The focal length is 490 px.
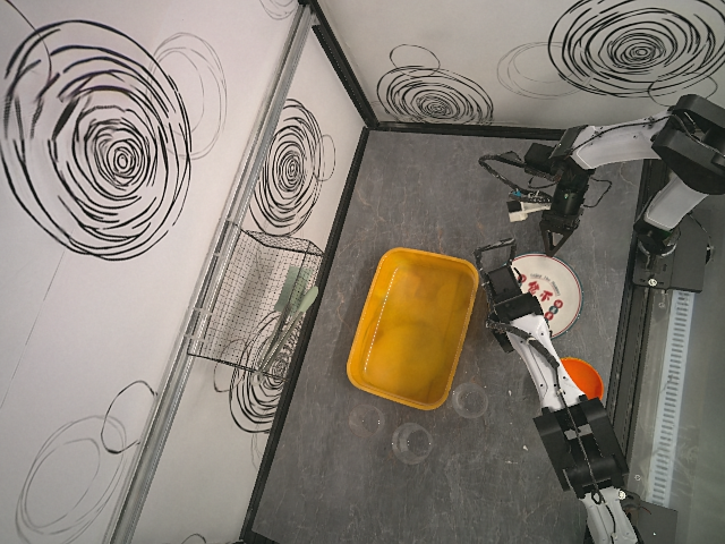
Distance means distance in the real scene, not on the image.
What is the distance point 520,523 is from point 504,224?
2.166ft

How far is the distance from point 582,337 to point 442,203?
18.49 inches

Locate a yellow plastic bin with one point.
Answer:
(425, 289)

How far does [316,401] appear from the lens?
4.011ft

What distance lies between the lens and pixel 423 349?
3.840ft

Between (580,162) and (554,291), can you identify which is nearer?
(580,162)

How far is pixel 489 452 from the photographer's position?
1056 mm

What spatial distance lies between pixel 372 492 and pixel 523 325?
57.9 centimetres

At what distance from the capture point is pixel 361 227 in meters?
1.33

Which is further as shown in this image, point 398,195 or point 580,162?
point 398,195

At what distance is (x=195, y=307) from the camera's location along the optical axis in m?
0.91

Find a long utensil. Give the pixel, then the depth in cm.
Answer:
[310,295], 91.8 cm

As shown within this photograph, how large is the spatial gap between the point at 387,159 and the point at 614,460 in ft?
3.13

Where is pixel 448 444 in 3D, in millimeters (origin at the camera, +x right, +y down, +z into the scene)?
(191, 385, 1089)

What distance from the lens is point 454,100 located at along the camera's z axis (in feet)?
4.23

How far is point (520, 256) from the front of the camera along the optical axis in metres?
1.10

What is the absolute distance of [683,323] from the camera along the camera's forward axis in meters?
1.00

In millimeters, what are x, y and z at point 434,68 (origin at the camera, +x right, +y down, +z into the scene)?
(175, -496, 1190)

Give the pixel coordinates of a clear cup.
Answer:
(367, 419)

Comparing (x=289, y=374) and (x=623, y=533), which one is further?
(x=289, y=374)
